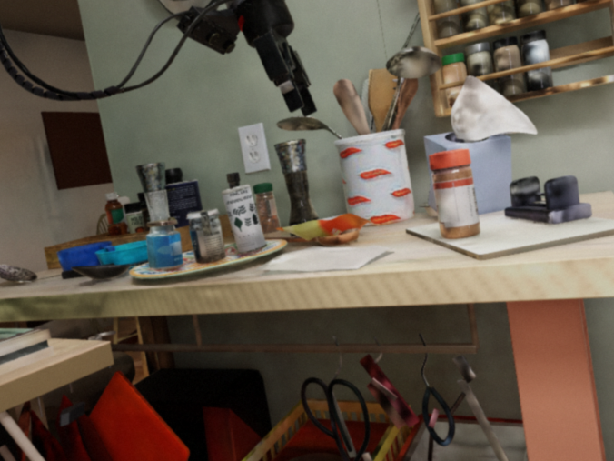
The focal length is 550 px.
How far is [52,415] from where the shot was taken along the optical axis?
4.091 ft

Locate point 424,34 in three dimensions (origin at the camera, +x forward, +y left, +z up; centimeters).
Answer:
(100.7, -21.9, 36.5)

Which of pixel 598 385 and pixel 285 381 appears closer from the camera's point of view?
pixel 598 385

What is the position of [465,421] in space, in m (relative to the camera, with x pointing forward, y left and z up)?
(1.084, -0.307, -0.369)

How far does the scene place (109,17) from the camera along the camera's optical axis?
1428 millimetres

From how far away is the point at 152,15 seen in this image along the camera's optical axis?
1.37 meters

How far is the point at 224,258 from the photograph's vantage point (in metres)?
0.95

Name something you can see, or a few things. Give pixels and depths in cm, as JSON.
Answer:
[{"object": "small black holder", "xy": [523, 193], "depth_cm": 81.8}, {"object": "red capped spice jar", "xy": [445, 185], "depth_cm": 72.7}, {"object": "utensil crock", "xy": [362, 181], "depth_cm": 104.8}]

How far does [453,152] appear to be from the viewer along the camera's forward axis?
71.6cm

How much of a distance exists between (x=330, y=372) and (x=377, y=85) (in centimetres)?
68.1

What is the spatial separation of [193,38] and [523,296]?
53.7 cm

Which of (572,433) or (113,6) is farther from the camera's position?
(113,6)

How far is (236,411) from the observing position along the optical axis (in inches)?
45.83

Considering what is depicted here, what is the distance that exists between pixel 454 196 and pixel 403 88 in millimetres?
388

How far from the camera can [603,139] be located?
1.00 m

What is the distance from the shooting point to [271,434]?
1.09m

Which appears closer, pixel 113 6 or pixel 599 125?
pixel 599 125

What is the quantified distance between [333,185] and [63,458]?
75.4cm
